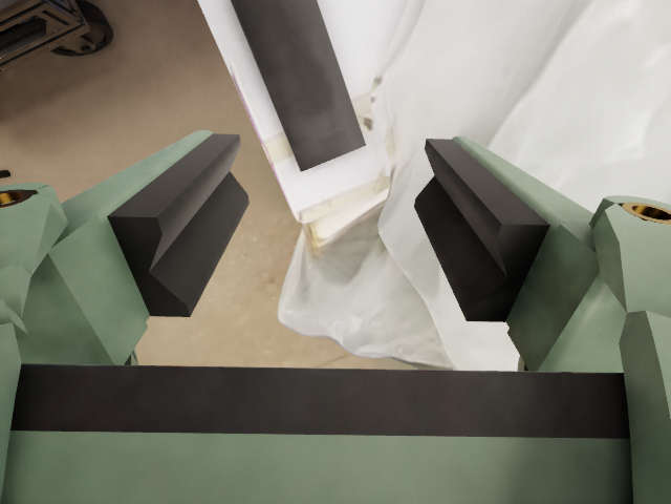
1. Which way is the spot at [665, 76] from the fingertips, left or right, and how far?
right: 9.6 cm
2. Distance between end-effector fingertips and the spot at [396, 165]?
7.2 cm
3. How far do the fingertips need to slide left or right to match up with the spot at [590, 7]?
right: 7.2 cm
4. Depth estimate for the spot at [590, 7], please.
8.8 cm
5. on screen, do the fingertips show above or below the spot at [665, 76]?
below
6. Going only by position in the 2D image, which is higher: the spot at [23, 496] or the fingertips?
the fingertips
